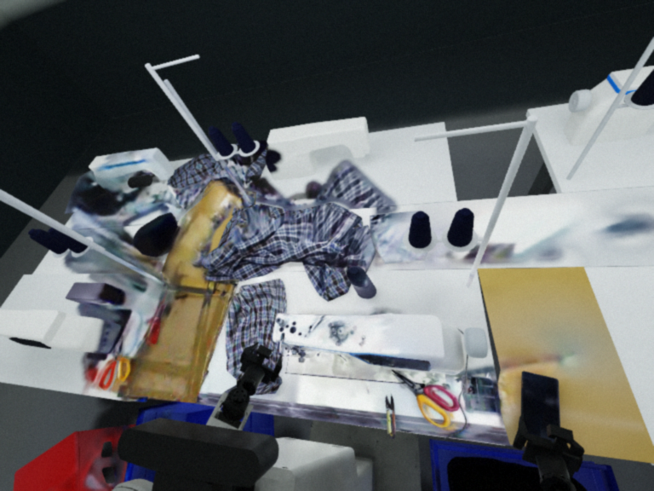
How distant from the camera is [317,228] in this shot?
1.284 meters

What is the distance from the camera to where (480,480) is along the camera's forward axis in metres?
1.050

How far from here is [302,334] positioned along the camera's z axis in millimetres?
851

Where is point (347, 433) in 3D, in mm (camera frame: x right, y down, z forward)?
(94, 878, 1321)

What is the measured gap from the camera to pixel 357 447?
1.284m

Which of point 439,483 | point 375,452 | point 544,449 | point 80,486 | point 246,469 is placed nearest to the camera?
point 246,469

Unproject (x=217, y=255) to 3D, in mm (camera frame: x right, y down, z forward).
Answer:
(-490, 44, 1265)

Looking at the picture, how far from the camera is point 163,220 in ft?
5.203

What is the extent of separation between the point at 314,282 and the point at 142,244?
1.006 meters

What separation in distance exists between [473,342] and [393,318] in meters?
0.213

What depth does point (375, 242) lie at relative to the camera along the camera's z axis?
3.964ft

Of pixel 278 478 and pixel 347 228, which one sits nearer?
pixel 278 478

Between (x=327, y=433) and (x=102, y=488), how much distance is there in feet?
3.920

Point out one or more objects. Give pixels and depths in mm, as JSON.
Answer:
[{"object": "white sewing machine", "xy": [415, 351], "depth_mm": 748}, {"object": "scissors", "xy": [422, 389], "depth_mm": 904}, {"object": "navy thread cone", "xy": [459, 228], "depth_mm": 719}]

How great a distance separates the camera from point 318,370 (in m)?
1.024

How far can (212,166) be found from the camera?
1791 millimetres

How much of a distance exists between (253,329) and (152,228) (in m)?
0.888
